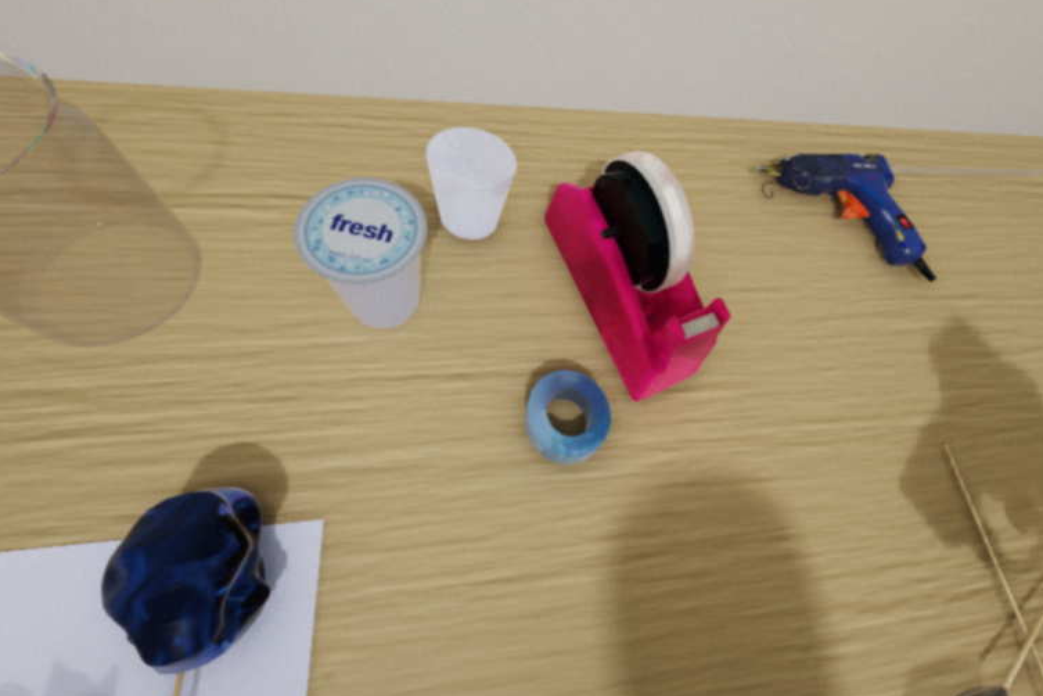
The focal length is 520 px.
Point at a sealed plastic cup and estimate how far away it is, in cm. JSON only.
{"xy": [373, 214], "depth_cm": 30.0}
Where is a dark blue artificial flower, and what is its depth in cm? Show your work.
Position in the image: (212, 542)
Opposite edges: (101, 600), (214, 659)
Size in the image = √((214 - 101)² + (659 - 600)²) = 127 px
Actual size ≈ 5.6 cm
Depth = focal length × actual size / size in the image = 520 × 5.6 / 127 = 22.9 cm
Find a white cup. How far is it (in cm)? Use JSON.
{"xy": [473, 210], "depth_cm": 36.8}
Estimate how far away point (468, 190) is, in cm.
34.5
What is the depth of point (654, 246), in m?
0.329
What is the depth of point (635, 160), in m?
0.337
